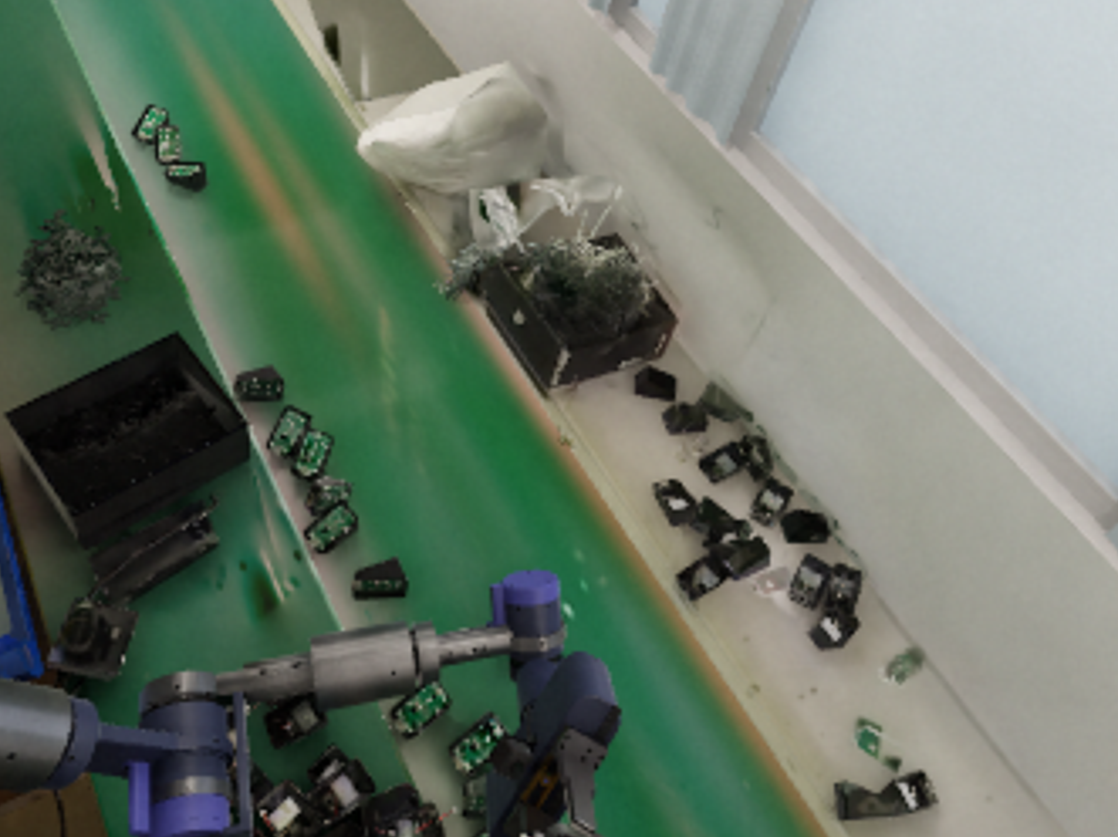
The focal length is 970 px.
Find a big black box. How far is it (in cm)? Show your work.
Location: (153, 410)
Endpoints: (97, 371), (170, 502)
Span in pixels = sqrt((170 - 97)**2 + (502 - 371)**2) = 150 px
True span ~ 19.5 cm
Distance = focal length * true span / span in pixels = 970 * 19.5 / 150 = 126.1 cm
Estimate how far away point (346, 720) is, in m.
1.099
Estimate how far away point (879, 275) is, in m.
1.212
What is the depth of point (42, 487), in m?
1.215
